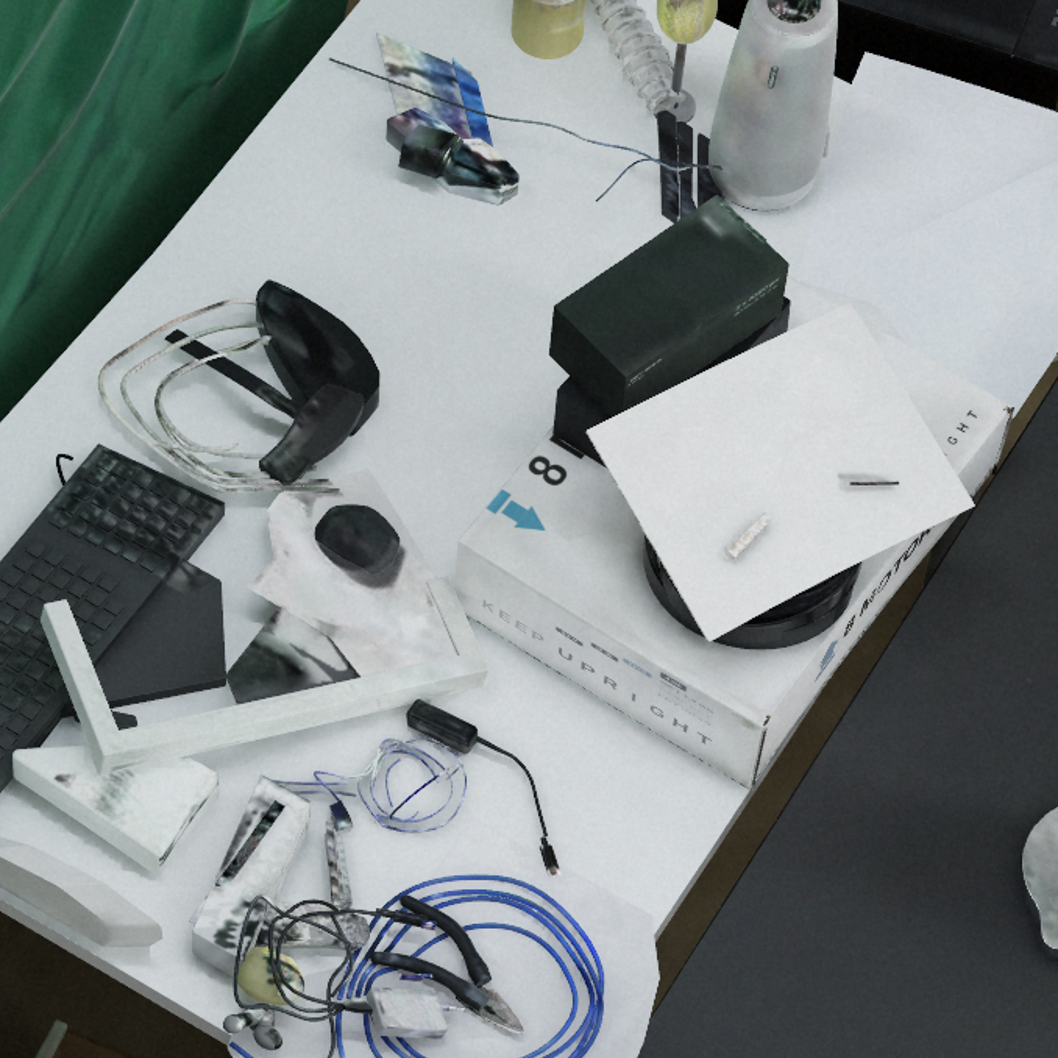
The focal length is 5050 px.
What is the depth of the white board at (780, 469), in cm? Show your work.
Actual size ~ 21.5 cm
Edge pixels: (725, 361), (834, 574)
Size in pixels = sqrt((834 - 725)**2 + (574 - 361)**2) = 239 px
Depth = focal length * actual size / size in pixels = 5050 * 21.5 / 239 = 454.3 cm
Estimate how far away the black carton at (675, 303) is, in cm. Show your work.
Actual size ~ 21.3 cm
Edge pixels: (570, 375), (767, 241)
Size in pixels = sqrt((767 - 570)**2 + (375 - 241)**2) = 238 px
Depth = focal length * actual size / size in pixels = 5050 * 21.3 / 238 = 452.0 cm
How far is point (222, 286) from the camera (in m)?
4.821
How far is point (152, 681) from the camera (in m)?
4.575
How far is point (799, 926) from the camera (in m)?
4.436
